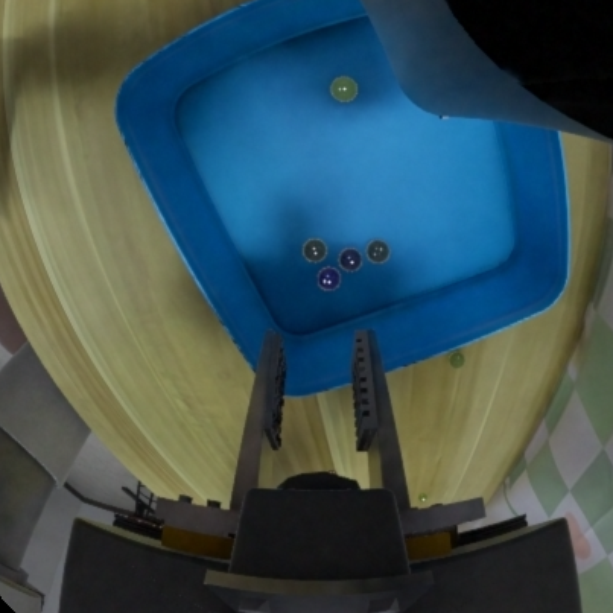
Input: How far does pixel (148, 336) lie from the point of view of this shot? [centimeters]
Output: 23.3 cm
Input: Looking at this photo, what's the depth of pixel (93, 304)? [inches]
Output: 8.6 in
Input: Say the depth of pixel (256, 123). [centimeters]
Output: 15.0 cm
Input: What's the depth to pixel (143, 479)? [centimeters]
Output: 38.8 cm
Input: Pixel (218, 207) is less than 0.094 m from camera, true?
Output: No
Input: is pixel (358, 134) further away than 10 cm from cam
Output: Yes
